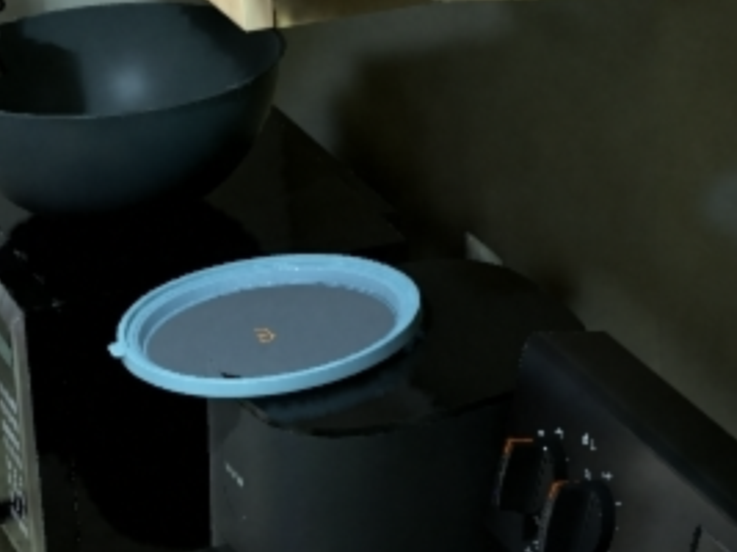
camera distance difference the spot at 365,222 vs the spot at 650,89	0.38 m
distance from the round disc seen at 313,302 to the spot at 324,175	0.32 m
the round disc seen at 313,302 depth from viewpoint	2.27 m
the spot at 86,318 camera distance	2.34 m
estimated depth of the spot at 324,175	2.57 m
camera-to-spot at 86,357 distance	2.35 m
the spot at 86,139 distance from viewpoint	2.35 m
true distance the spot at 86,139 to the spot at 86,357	0.17 m
